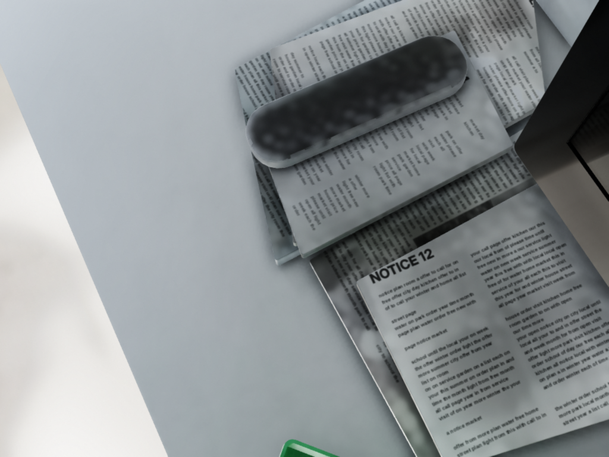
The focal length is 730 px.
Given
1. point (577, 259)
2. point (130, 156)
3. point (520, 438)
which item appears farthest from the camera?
point (130, 156)

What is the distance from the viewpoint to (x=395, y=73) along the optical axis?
0.436m

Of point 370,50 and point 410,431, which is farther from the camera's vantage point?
point 370,50

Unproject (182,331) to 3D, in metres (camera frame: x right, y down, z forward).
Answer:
(-0.073, 0.062, 0.437)

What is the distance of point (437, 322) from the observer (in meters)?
0.408

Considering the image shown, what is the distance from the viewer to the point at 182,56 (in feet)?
1.646

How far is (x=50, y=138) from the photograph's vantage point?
1.591 feet

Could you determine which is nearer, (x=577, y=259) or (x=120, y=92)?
(x=577, y=259)

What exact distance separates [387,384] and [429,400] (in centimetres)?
2.4

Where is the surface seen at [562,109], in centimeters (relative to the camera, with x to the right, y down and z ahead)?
(12.4, -5.7, 35.0)

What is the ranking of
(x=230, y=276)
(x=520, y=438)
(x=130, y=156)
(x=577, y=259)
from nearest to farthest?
(x=520, y=438)
(x=577, y=259)
(x=230, y=276)
(x=130, y=156)

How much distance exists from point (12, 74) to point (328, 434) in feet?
1.055

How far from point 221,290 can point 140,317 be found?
0.051m

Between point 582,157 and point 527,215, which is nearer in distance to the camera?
point 582,157

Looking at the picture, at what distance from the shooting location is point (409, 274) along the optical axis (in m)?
0.418

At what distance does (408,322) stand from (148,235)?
0.170m

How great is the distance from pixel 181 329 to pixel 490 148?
21.2 cm

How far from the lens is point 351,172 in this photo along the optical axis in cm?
43.1

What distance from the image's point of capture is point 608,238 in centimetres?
36.5

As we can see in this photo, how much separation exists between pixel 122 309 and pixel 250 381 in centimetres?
9.0

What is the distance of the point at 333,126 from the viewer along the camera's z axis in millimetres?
426

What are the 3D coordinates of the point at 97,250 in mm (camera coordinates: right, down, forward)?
(-129, 14, 457)

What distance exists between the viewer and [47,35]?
0.512 meters
